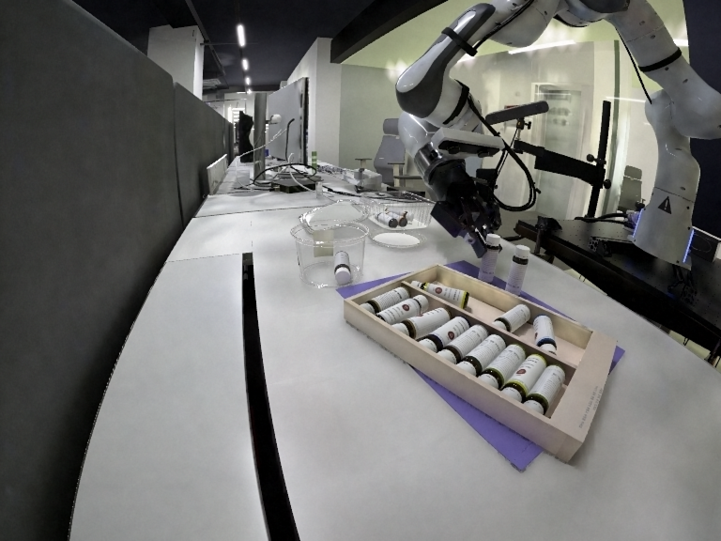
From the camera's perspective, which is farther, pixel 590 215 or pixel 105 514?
pixel 590 215

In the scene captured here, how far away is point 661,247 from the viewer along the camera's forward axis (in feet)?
1.443

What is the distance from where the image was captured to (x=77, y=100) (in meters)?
0.210

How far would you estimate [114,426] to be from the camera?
187 mm

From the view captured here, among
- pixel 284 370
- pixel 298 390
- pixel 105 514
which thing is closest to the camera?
pixel 105 514

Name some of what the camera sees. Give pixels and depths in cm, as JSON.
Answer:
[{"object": "purple paper sheet", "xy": [521, 455], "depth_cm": 19.1}, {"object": "bottle", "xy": [491, 260], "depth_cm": 44.6}]

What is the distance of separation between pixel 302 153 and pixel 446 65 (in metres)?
0.837

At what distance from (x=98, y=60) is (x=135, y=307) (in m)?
0.368

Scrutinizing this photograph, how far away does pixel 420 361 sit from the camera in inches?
11.17

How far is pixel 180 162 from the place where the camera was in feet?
2.518

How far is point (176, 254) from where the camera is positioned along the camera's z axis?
54.5 cm

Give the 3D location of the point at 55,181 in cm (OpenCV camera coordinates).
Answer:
(-30.2, -8.8, 19.5)

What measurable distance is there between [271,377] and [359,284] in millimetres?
214

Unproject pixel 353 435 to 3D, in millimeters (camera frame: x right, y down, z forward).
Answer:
(-5, 128, 220)

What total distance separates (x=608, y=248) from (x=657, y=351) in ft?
1.062

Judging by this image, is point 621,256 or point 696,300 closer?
point 696,300

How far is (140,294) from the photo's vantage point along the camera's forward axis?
1.410ft

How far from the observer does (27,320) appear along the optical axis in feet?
0.484
